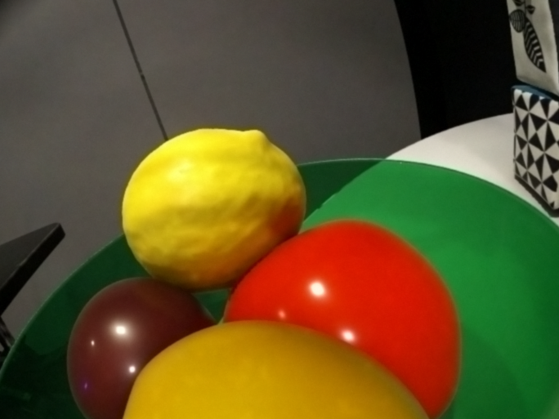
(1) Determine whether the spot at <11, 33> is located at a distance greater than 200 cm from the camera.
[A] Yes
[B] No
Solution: B
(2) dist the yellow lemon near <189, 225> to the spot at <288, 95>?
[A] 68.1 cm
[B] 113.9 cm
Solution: B
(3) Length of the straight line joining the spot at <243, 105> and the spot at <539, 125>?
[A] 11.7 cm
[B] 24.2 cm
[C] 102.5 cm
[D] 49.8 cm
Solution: C
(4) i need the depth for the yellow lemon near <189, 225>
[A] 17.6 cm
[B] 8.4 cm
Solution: B
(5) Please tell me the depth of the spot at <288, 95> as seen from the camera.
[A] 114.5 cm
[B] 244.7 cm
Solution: A
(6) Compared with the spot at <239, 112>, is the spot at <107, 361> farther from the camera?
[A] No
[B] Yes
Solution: A
